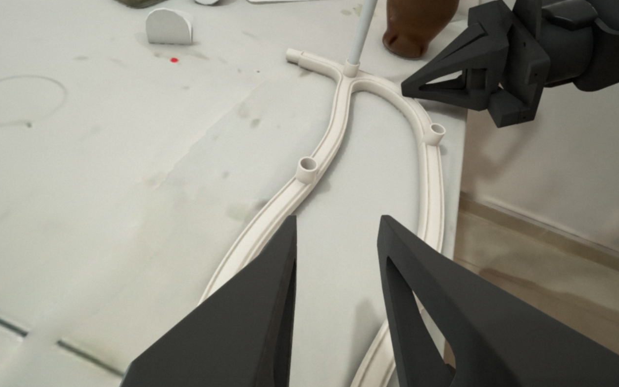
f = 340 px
Q: For this image, determine the depth of the small white clip located at (169,29).
A. 14.4 centimeters
B. 50.7 centimeters
C. 33.3 centimeters
D. 21.9 centimeters
A: C
Q: How far away does the white pole located at (354,60) sit from the point where this was shot?
A. 126.5 centimeters
B. 32.4 centimeters
C. 64.0 centimeters
A: B
Q: Camera-to-spot at (417,370) range?
A. 5.9 centimeters
B. 9.5 centimeters
A: B
Q: 60 centimeters — is the spot at (156,40) closer than that to the camera?
A. Yes
B. No
A: A
